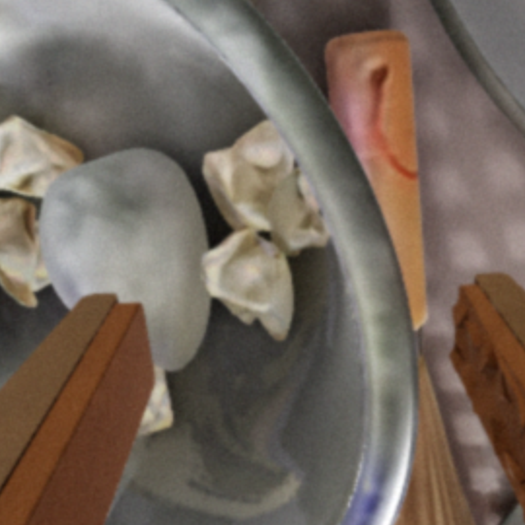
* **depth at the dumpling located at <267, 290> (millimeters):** 190
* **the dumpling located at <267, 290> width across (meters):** 0.038
